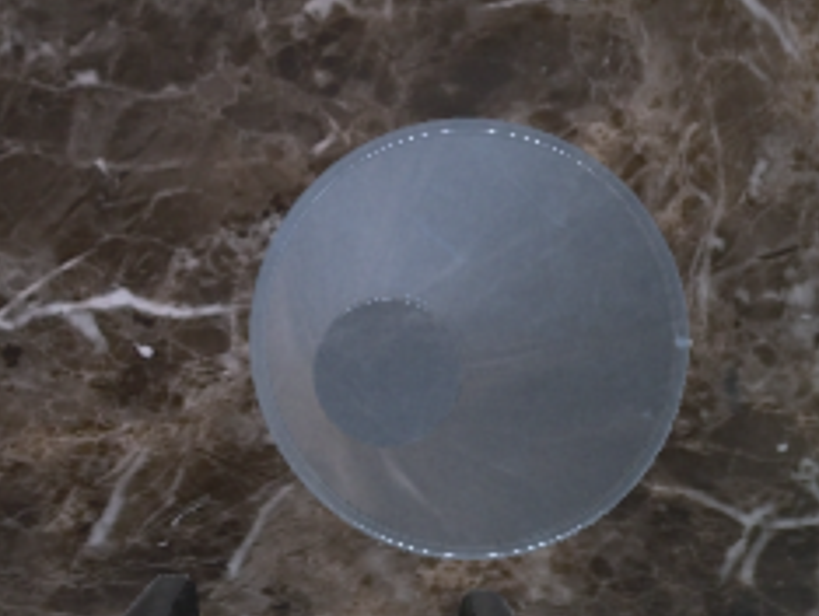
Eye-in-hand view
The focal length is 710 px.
The width of the tall blue-grey glass at x=446, y=390 is 83 millimeters.
